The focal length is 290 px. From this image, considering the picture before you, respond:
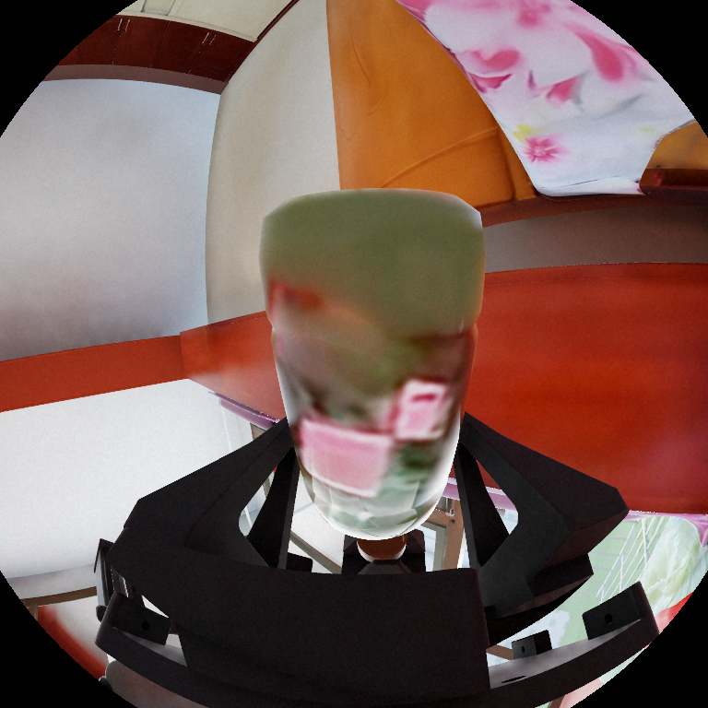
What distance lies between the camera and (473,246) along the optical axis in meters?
0.055

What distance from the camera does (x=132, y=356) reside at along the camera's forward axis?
133.9 centimetres

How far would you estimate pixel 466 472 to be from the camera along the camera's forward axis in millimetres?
95

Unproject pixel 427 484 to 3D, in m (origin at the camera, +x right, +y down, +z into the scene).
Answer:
(0.024, 0.042, 0.084)

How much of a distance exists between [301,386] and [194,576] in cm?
4.9

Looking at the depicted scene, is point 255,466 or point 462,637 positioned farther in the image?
point 255,466

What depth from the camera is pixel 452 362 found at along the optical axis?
0.064 meters

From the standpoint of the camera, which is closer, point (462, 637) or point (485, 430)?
point (462, 637)

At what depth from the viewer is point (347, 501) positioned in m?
0.084

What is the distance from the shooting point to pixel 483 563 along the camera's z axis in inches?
2.79

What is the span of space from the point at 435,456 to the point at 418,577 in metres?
0.047

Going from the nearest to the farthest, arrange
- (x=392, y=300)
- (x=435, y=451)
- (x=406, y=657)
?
1. (x=406, y=657)
2. (x=392, y=300)
3. (x=435, y=451)

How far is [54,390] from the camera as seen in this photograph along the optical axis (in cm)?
96.6

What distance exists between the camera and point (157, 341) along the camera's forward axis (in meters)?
1.454

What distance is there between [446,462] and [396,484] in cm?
2.0

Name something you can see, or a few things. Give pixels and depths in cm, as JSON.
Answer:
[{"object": "olive green bottle", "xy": [348, 357], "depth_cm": 6.1}]

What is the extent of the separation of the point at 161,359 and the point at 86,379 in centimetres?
51.6

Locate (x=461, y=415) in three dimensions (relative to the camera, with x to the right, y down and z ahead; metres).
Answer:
(0.032, 0.019, 0.081)
